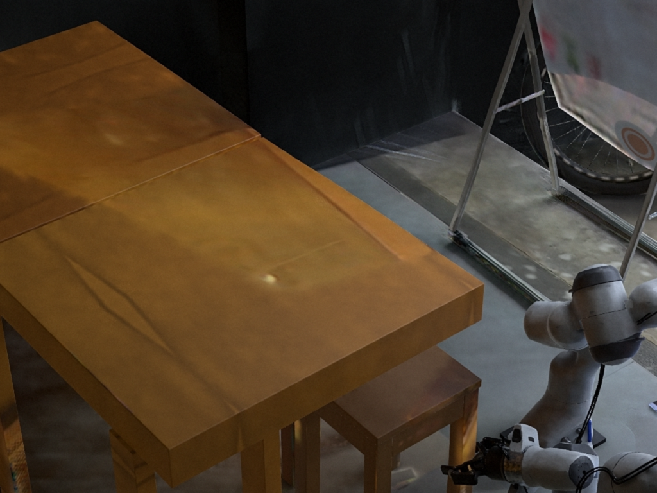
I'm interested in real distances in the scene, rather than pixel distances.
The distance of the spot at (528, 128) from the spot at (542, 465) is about 2.05 m.
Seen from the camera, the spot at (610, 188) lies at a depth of 4.89 m.
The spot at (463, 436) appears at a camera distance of 3.13 m.
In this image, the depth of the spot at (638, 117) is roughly 3.81 m.
